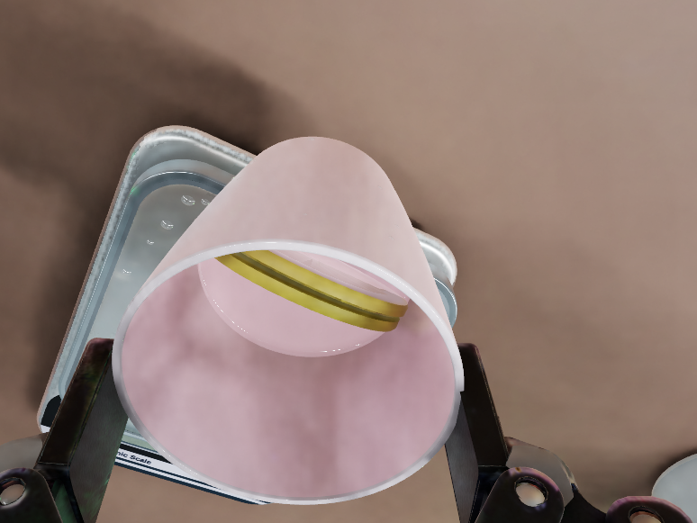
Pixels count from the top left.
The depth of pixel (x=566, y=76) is 24.3 cm.
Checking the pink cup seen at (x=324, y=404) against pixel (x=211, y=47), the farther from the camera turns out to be pixel (x=211, y=47).
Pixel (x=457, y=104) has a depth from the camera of 24.7 cm.
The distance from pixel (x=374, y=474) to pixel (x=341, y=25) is 15.8 cm.
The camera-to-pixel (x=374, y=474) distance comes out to 15.1 cm.
